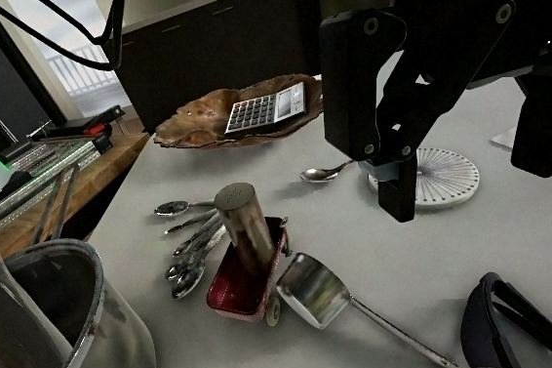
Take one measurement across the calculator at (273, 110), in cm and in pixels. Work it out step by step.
True size ≈ 13.7 cm
Edge pixels: (227, 125), (305, 100)
Apparent size = √((305 − 227)² + (125 − 100)²) = 82 px
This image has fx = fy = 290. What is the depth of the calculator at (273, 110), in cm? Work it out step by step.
Depth = focal length × true size / apparent size = 290 × 13.7 / 82 = 48.5 cm
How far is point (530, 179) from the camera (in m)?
0.278
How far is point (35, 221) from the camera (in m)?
0.478
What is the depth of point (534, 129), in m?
0.154
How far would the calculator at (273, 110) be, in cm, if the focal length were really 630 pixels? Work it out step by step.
Depth = focal length × true size / apparent size = 630 × 13.7 / 82 = 105.3 cm
